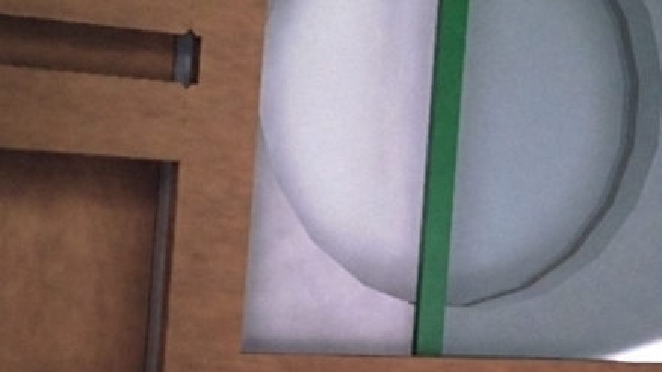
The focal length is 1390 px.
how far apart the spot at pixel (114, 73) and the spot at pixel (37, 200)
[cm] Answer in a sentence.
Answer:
The distance is about 3.1 centimeters.
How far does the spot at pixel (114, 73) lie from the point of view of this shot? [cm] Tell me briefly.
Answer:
Around 27.8 centimeters.
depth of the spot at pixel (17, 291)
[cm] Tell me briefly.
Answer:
Somewhere near 28.5 centimeters.
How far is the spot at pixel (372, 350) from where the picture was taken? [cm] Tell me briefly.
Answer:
Close to 29.5 centimeters.
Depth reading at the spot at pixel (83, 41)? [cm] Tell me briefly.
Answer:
Approximately 27.6 centimeters.
